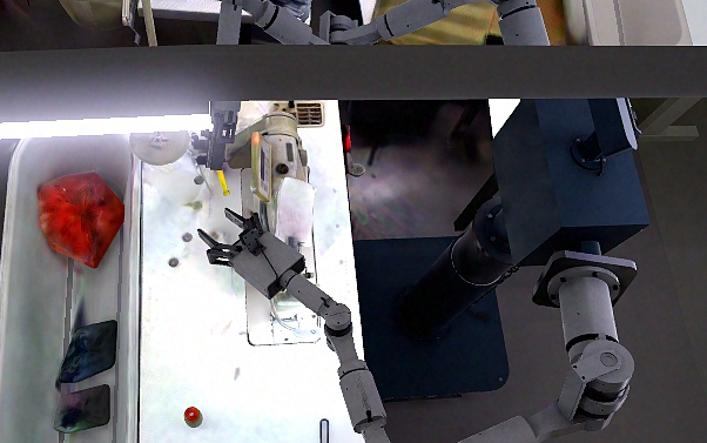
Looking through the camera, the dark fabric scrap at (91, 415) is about 1.76 meters away.
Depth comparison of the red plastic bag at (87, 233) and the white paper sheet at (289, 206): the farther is the red plastic bag.
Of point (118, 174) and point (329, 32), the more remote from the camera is point (118, 174).
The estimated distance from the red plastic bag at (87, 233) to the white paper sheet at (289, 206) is 0.66 meters.
